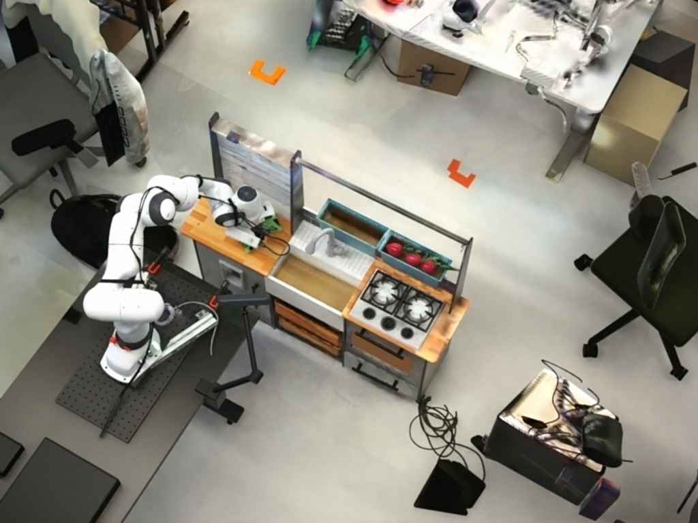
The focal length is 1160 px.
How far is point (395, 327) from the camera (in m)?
4.286
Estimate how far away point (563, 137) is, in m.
5.335
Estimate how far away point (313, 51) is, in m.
5.532
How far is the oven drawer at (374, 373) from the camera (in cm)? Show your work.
Physical size ~ 33.3 cm
Opposite edges: (344, 358), (417, 394)
Apparent size = sqrt((417 - 344)**2 + (394 - 358)**2) = 81 px
Distance = focal length * physical size / apparent size = 1160 * 33.3 / 81 = 476.9 cm
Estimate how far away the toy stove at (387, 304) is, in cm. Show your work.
Physical size ~ 29.7 cm
Opposite edges: (362, 291), (432, 328)
Apparent size = sqrt((432 - 362)**2 + (328 - 291)**2) = 79 px
Distance = focal length * physical size / apparent size = 1160 * 29.7 / 79 = 436.1 cm
